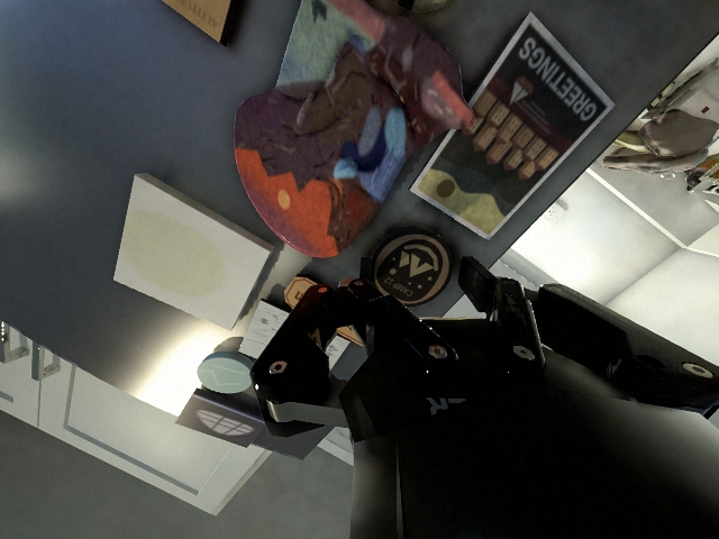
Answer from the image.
> What's the camera depth reading for the multicoloured fridge magnet at (326, 104), in cm? No need to be exact.
Around 12 centimetres.
> does the spot at pixel (503, 291) sit closer to the lens than the spot at pixel (71, 335) does
True or false?
true
> how far is the postcard fridge magnet at (546, 119) from the multicoloured fridge magnet at (326, 104) in real life
Give it in cm. No need to be exact.
It comes to 12 centimetres.
> Which of the white fridge magnet at (201, 276) and the postcard fridge magnet at (546, 119) is at the front, depth-wise?
The postcard fridge magnet is nearer the lens.
> distance the white fridge magnet at (201, 276) and the spot at pixel (71, 335)
Give it in cm. No need to be exact.
That's roughly 20 centimetres.
> dist the spot at pixel (703, 56) to the spot at pixel (440, 346), in cm? No need to be exact.
~87 centimetres
> From the viewpoint of this shot, is the spot at pixel (677, 316) under 30 centimetres away? True or false?
false
> Which of the spot at pixel (703, 56) and the spot at pixel (440, 346) is at the greater distance from the camera?
The spot at pixel (703, 56) is farther.
